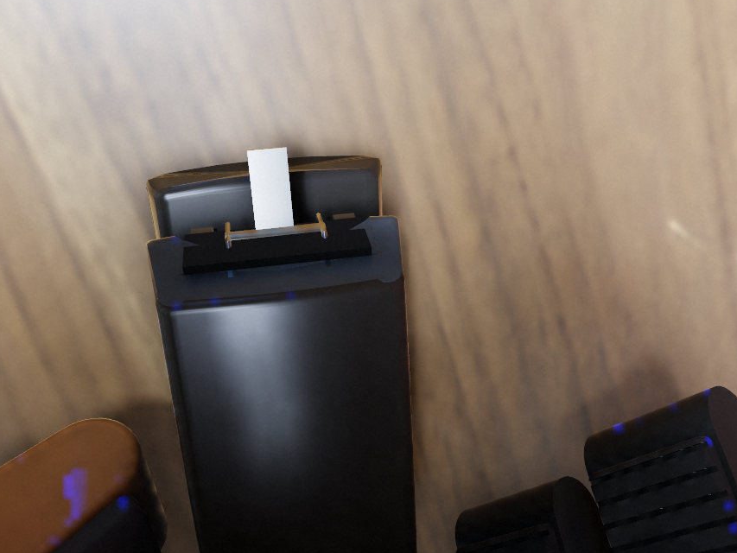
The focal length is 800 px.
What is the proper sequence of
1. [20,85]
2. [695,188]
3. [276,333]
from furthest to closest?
1. [695,188]
2. [20,85]
3. [276,333]

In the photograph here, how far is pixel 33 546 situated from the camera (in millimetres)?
107

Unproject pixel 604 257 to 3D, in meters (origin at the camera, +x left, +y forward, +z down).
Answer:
(-0.044, 0.151, -0.003)

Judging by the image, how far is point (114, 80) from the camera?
0.404ft

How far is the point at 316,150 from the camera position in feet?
0.437

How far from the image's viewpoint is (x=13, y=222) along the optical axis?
129mm

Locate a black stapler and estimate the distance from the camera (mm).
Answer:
(305, 295), 101 mm

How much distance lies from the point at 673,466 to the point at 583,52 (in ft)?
0.222

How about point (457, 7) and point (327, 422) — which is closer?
point (327, 422)

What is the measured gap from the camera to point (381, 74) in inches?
5.11

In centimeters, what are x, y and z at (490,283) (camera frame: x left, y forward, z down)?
(-2.3, 14.9, 0.1)

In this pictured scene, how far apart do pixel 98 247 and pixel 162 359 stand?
0.024 metres

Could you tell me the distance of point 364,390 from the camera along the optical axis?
10.4 centimetres

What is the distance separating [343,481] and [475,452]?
0.210 feet

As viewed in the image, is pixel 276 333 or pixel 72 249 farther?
pixel 72 249

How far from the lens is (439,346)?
6.02 inches

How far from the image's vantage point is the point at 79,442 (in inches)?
4.70
